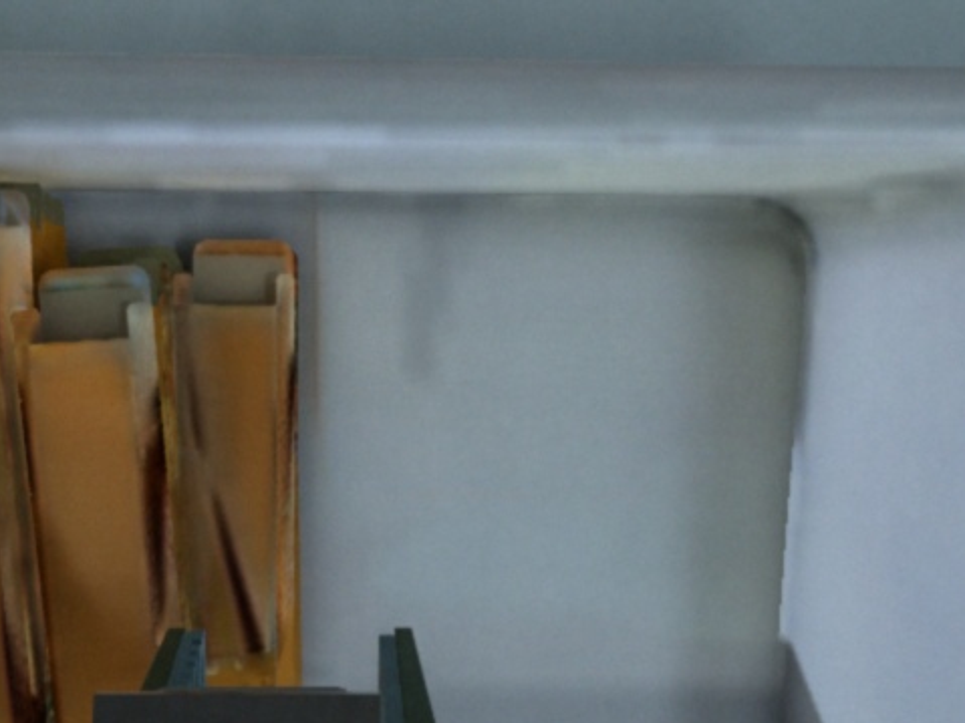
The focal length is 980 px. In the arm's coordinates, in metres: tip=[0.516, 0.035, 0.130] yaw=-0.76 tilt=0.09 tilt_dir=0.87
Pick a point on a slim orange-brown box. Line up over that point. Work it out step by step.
Slim orange-brown box: pixel (129, 528)
Going straight down, the gripper lands at: (305, 554)
Offset right in the image ≈ -0.040 m
Offset up in the image ≈ 0.020 m
Image right, in the arm's axes = (cos(yaw), sin(yaw)) = (cos(-0.76), sin(-0.76)) = (0.725, -0.689)
Image up, in the arm's axes = (-sin(yaw), cos(yaw)) = (0.689, 0.725)
Move = offset right · image right + offset up · image up = -0.040 · (0.725, -0.689) + 0.020 · (0.689, 0.725) = (-0.015, 0.042) m
New position = tip + move = (0.516, 0.035) + (-0.015, 0.042) = (0.501, 0.077) m
Length of the move = √((-0.015)² + 0.042²) = 0.045 m
Lined up before moving (within 0.02 m)? 0.045 ≥ 0.02, so no
